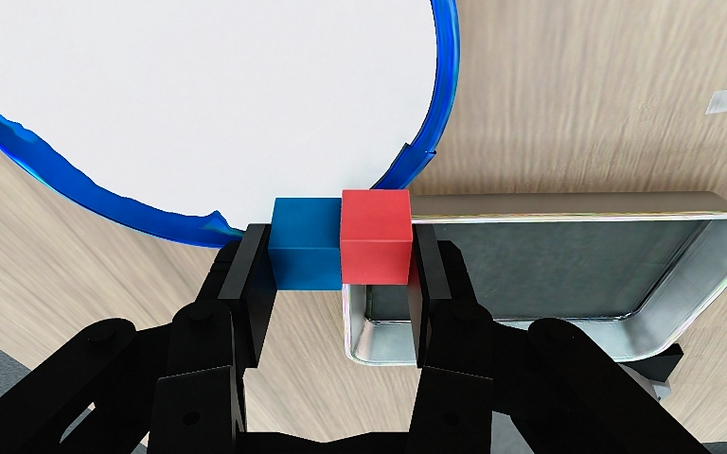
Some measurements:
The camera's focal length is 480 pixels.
Operator: What's the overall length of the red block @ [377, 232]? Answer in a sentence.
Robot: I make the red block @ [377, 232] about 28 mm.
Operator: Which one's further back, the blue block @ [310, 220] or the grey tray @ [679, 310]? Answer in a sentence.
Robot: The grey tray is the more distant one.
Operator: Depth of the red block @ [377, 232] from the viewer? Tell me briefly.
Robot: Somewhere near 132 mm.
Operator: For a two-finger grasp, how wide is the red block @ [377, 232]? Tell me briefly.
Robot: The red block @ [377, 232]: about 20 mm.
